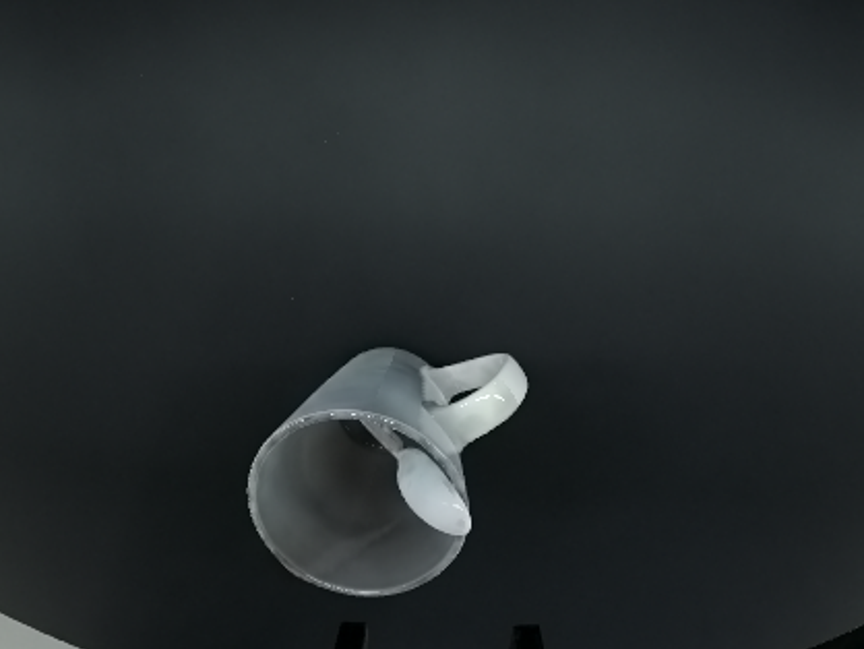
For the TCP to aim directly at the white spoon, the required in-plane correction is 5 mm right and 9 mm up.
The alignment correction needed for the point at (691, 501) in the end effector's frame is 184 mm right and 81 mm down.
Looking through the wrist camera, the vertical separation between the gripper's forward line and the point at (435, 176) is 138 mm up.
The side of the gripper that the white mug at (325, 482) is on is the left.
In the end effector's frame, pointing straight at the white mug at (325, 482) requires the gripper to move down.
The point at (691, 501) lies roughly 274 mm from the fingertips.
